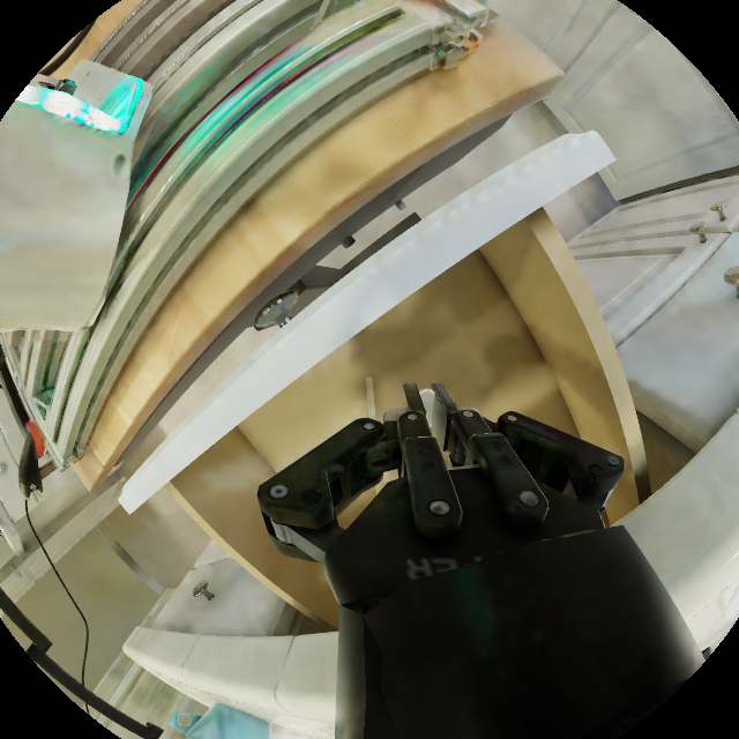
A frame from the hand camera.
I need the depth offset of pixel x=230, y=610 relative to pixel x=273, y=703, please. (Unit: cm)
Just about 13.9 cm.
I need the depth offset of pixel x=478, y=304 relative to pixel x=312, y=204, please. (Unit: cm)
Just about 7.1 cm.
I need the depth offset of pixel x=648, y=349 relative to pixel x=596, y=377, please. (Unit: cm)
Just about 5.6 cm.
How far back from the lens is pixel x=501, y=109 in cm?
Approximately 11.8 cm.
I need the actual distance from pixel x=596, y=377 to pixel x=648, y=349, not the on-screen one. (Unit: cm)
It comes to 13.5 cm.
distance from pixel x=478, y=304 to pixel x=312, y=204 in cm?
It comes to 13.5 cm.
Could you work out the distance between pixel x=230, y=610 and pixel x=273, y=703 in cm?
~17.6 cm
